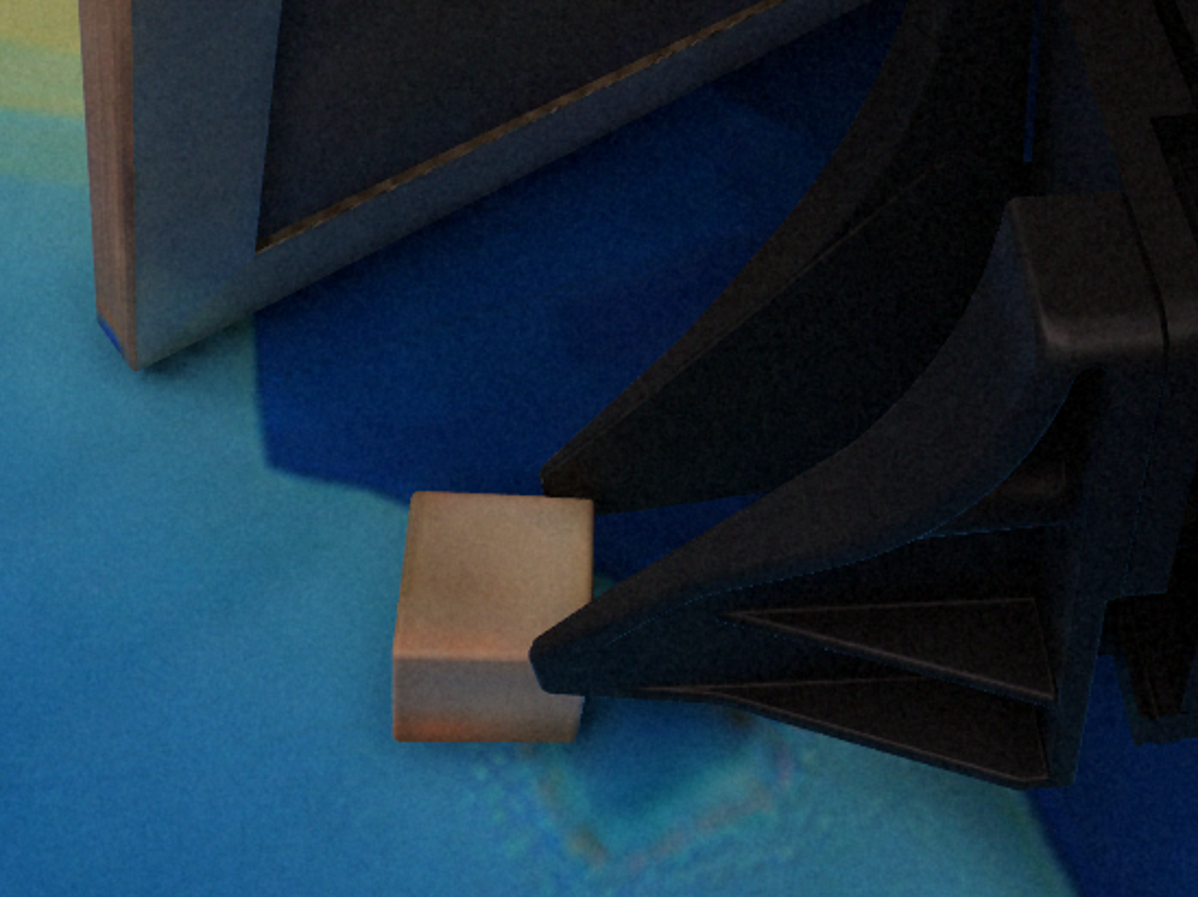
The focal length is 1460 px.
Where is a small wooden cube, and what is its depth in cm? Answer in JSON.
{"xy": [465, 653], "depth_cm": 22.1}
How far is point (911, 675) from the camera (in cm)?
22.0
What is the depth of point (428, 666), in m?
0.222
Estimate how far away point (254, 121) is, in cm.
24.2
